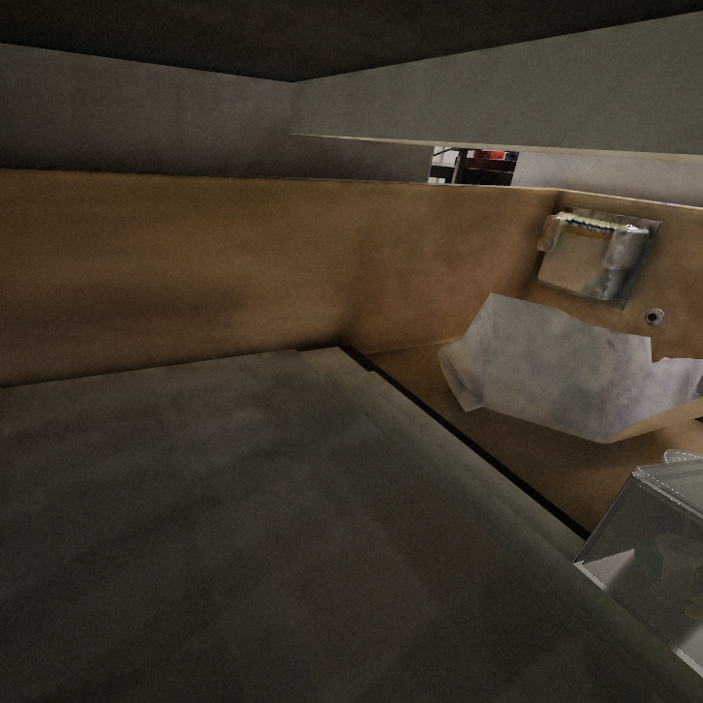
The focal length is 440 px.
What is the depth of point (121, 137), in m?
0.166
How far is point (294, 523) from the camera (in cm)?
8.7
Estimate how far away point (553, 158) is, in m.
0.250
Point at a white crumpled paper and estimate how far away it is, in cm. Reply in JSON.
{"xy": [542, 356], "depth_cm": 15.6}
